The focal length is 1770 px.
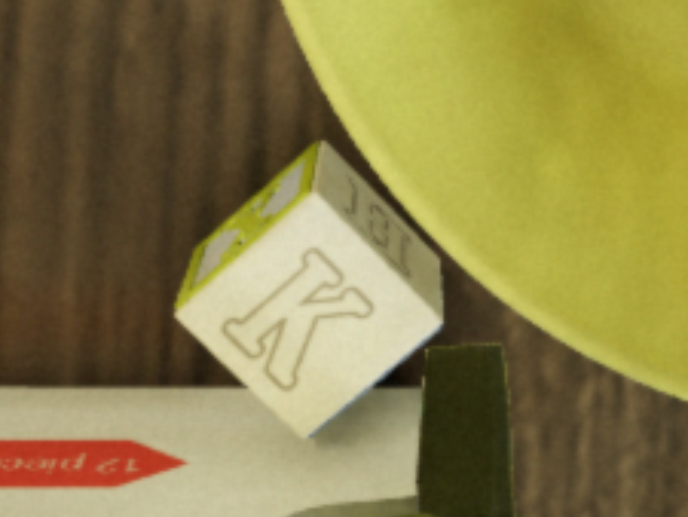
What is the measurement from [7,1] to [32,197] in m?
0.03

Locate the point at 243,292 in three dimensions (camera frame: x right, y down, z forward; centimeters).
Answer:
(-1.5, 0.5, 26.6)

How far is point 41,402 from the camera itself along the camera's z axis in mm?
297

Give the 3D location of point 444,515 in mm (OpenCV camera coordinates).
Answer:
(7, 19, 130)

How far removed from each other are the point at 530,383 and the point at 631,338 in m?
0.07

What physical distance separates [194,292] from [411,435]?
0.04m

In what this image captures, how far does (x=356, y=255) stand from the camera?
263 millimetres

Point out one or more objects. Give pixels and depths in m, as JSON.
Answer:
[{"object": "small wooden cube", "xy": [264, 310], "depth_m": 0.266}]

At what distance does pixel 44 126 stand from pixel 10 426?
49 mm

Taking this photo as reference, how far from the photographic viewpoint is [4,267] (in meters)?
0.30

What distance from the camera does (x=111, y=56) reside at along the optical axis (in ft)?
0.93

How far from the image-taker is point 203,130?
288mm

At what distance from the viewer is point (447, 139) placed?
23.1cm

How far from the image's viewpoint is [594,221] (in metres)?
0.24

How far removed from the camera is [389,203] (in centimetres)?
29.1
